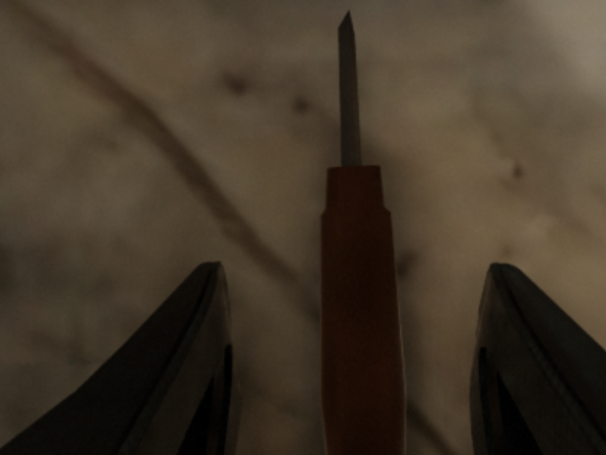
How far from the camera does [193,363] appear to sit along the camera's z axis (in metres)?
0.073

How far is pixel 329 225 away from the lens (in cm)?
10.2

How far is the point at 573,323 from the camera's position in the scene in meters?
0.075

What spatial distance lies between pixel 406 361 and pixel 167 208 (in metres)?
0.050

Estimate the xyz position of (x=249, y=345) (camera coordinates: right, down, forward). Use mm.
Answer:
(-9, 21, 114)

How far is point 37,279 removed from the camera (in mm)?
111

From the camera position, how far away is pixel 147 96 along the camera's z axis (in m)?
0.108

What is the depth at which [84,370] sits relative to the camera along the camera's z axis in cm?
11.4

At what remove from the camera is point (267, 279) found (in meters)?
0.113

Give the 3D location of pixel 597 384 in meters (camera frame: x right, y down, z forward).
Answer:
(0.030, 0.016, 0.063)

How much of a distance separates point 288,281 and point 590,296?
5.3 cm

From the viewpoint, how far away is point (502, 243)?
112 mm

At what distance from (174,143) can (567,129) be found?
6.8cm

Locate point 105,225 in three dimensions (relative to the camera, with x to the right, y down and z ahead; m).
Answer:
(-0.034, 0.000, 0.112)

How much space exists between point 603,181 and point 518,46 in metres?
0.028

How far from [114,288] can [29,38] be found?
0.042m

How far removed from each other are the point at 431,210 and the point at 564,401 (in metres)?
0.055

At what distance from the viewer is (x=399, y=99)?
110mm
